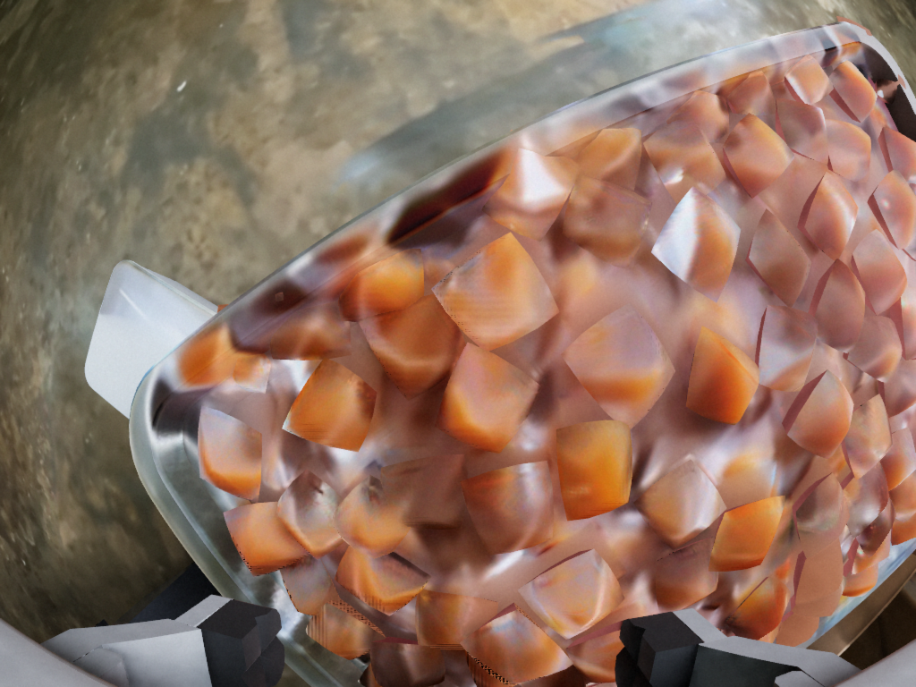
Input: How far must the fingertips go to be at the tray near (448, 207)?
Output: 10.5 cm
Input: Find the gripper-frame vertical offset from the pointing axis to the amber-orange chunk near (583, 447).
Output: 4.0 cm up
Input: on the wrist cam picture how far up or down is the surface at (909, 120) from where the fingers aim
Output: 16.9 cm up
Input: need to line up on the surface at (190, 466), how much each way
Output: 9.0 cm to the left; 2.7 cm up
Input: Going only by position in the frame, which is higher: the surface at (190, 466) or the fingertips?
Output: the surface at (190, 466)
